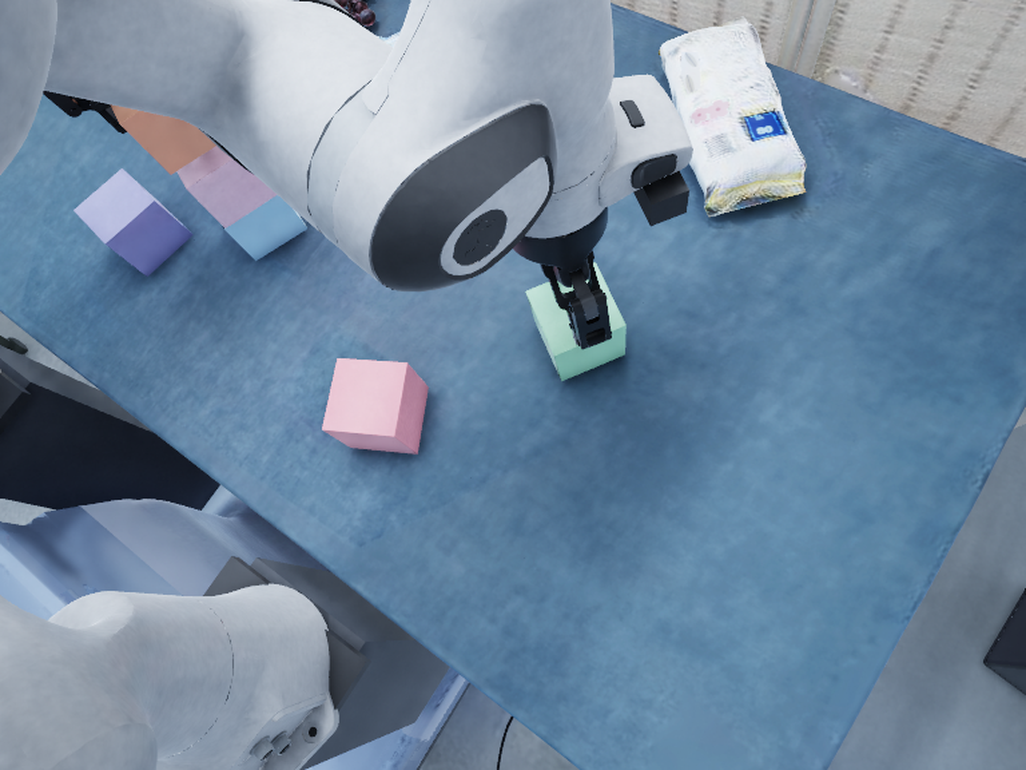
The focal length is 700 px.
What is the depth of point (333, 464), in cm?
69.7
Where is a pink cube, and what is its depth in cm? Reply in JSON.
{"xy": [360, 393], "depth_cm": 64.1}
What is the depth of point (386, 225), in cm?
30.2
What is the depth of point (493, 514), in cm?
65.5
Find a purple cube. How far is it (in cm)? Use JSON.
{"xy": [144, 222], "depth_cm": 76.4}
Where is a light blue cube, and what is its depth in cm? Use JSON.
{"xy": [275, 233], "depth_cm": 77.6}
